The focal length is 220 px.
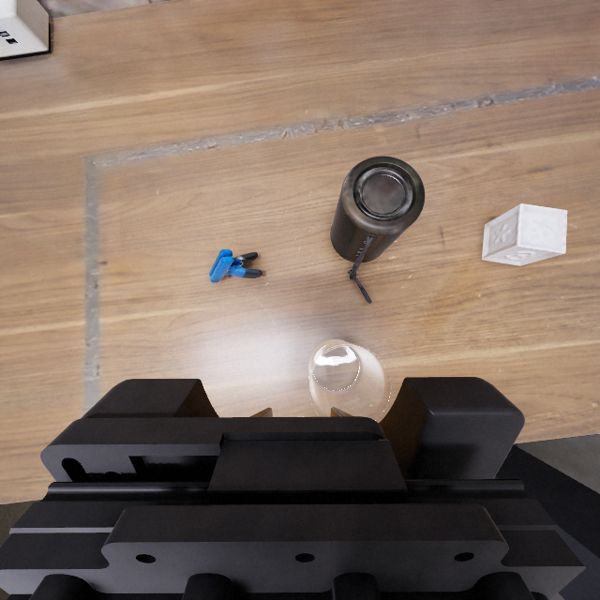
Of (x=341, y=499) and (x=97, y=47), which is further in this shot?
(x=97, y=47)

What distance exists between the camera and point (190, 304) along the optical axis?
30.4cm

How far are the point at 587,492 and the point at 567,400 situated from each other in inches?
15.60

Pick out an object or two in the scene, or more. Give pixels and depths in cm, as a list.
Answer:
- white box [517, 229]: 25.1 cm
- black speaker [359, 217]: 20.5 cm
- blue bag clip [223, 266]: 25.0 cm

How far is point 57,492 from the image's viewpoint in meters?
0.037

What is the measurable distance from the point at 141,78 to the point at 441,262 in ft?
1.774

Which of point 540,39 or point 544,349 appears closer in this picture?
point 544,349

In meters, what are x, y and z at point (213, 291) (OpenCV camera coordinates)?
(-0.121, -0.012, 0.305)

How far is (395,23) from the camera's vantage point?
0.349 meters

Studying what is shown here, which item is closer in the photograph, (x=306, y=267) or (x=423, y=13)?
(x=306, y=267)

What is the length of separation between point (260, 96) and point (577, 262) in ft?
1.677

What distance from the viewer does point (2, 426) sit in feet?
0.957

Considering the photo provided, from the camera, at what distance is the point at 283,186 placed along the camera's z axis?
1.054 ft

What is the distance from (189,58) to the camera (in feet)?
1.154

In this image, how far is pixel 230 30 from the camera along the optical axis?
0.356m

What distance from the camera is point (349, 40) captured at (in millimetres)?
347

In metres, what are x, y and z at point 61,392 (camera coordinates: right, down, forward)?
(-0.320, 0.124, 0.295)

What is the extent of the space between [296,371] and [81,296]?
321 millimetres
